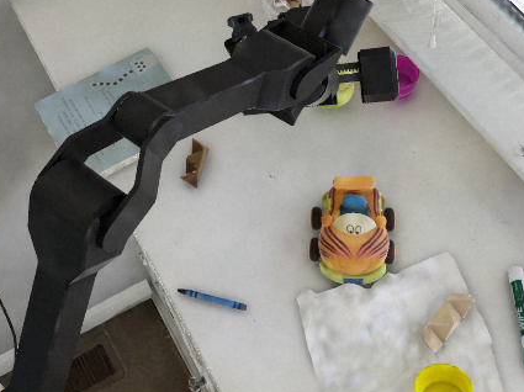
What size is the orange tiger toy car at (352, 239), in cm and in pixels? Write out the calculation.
Real span ~ 12.3 cm
Opposite edges: (352, 176), (352, 283)
Apparent span = 283 - 176 = 107 px
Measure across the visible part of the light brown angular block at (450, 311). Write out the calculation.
Real span ~ 7.1 cm
Opposite edges: (426, 344), (465, 294)
Apparent span = sqrt((465 - 426)**2 + (344 - 294)**2) = 63 px
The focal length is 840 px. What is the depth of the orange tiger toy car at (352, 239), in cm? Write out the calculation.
Distance from the camera = focal length * real span / apparent span = 840 * 12.3 / 107 = 96.6 cm
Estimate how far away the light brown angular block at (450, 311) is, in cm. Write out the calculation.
Distance from the camera = focal length * real span / apparent span = 840 * 7.1 / 63 = 94.7 cm
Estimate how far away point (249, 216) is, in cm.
103.6
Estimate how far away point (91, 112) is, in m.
1.142
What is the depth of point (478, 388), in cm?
87.3
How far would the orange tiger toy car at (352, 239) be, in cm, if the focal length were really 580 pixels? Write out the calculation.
Distance from the camera = focal length * real span / apparent span = 580 * 12.3 / 107 = 66.7 cm
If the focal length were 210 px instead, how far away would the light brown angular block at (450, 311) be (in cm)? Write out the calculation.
Distance from the camera = focal length * real span / apparent span = 210 * 7.1 / 63 = 23.7 cm
